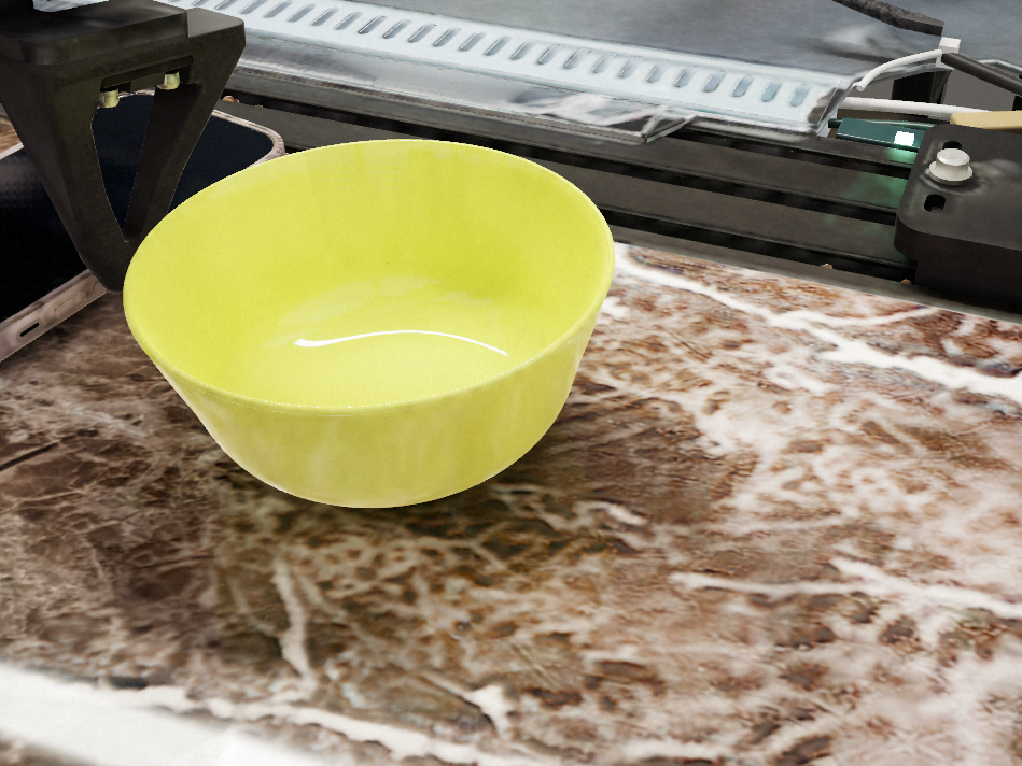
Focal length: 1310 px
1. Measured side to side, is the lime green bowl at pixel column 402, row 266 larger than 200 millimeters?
no
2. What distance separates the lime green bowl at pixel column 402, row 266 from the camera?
About 365 millimeters.
